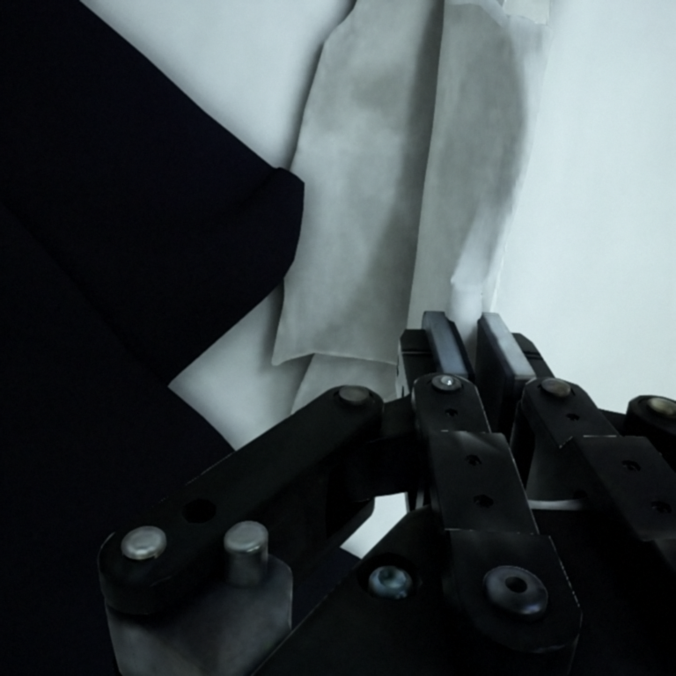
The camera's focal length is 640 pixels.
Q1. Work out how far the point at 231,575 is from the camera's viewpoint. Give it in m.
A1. 0.085

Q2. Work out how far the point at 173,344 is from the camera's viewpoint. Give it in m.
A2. 0.197

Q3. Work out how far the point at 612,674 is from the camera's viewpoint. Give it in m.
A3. 0.070

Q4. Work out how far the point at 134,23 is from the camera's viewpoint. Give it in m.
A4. 0.165

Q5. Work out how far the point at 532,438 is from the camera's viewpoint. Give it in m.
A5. 0.123

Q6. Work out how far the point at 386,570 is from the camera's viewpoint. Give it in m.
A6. 0.083

